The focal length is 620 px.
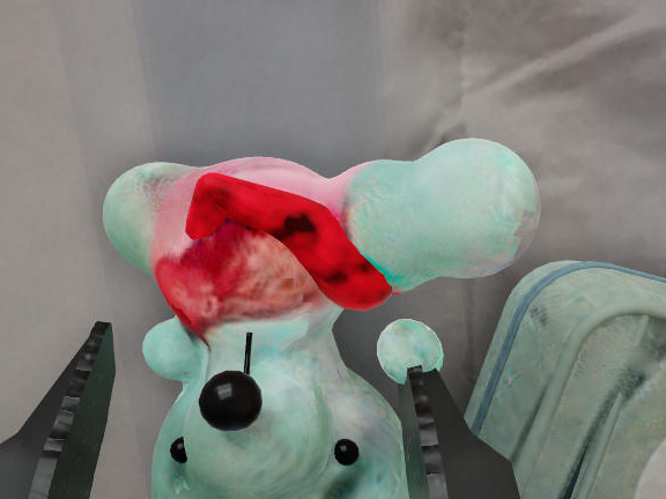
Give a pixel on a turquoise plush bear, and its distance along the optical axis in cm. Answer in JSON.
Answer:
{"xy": [288, 260], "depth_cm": 11.0}

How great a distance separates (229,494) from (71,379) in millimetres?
35

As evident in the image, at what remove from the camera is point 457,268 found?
0.112 m

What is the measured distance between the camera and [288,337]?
11.8 centimetres

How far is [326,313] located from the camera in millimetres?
120

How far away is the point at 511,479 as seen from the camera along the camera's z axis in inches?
3.80

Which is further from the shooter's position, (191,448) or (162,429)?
(162,429)

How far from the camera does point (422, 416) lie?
10.4 cm

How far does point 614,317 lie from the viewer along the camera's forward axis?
5.17 inches

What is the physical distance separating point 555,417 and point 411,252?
0.182 feet

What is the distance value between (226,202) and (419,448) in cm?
5.3

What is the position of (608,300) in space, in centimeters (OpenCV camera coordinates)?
(5.8, 1.1, 13.5)

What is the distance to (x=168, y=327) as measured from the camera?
136 mm

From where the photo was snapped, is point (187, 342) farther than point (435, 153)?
Yes

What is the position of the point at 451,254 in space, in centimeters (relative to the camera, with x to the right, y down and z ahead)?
(2.1, 0.1, 11.0)

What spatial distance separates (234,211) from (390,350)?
3.9 centimetres

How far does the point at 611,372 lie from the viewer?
133 mm
